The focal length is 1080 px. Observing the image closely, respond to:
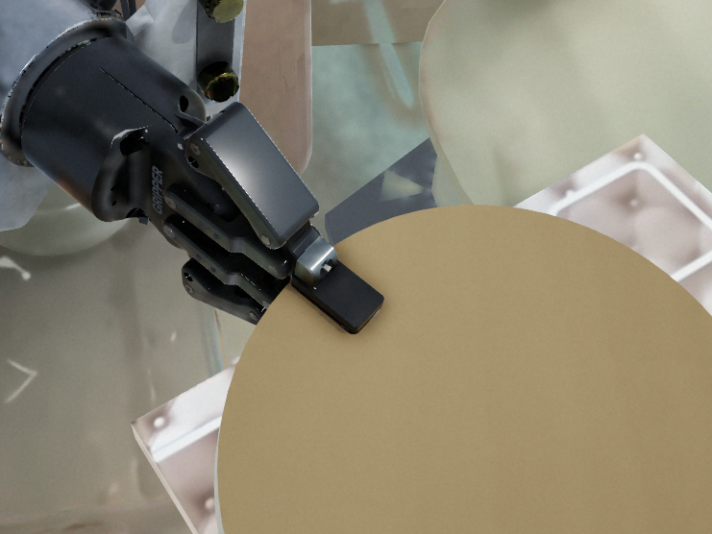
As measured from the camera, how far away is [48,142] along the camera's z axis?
0.487 metres

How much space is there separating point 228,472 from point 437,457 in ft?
0.281

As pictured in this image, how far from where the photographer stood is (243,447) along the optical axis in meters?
0.435

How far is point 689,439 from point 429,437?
0.387ft

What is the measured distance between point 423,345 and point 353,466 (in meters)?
0.064

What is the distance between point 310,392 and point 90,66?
0.576ft

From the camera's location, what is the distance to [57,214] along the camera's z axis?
5.995 feet

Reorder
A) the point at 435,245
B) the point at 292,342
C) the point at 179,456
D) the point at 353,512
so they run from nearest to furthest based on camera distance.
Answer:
the point at 353,512 → the point at 292,342 → the point at 435,245 → the point at 179,456

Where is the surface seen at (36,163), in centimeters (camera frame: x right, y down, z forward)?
(-14.7, -4.8, 50.4)

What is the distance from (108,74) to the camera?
0.484 meters

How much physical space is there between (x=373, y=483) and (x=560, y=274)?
0.138m

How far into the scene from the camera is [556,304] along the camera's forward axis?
495mm

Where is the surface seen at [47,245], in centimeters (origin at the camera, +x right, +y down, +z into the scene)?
(-52.7, -3.7, 187.3)

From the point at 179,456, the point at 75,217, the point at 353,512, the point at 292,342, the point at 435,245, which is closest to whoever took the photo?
the point at 353,512

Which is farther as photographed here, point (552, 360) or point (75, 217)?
point (75, 217)

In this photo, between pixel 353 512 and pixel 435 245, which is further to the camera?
pixel 435 245

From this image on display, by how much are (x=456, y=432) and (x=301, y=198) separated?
118mm

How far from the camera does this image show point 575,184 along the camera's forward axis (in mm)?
694

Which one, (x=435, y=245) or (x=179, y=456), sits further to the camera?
(x=179, y=456)

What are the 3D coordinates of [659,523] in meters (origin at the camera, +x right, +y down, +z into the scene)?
(0.127, 0.108, 0.451)

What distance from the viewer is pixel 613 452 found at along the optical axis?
46.3 cm

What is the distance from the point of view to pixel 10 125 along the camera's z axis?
1.630 ft

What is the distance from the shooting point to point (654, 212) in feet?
2.233
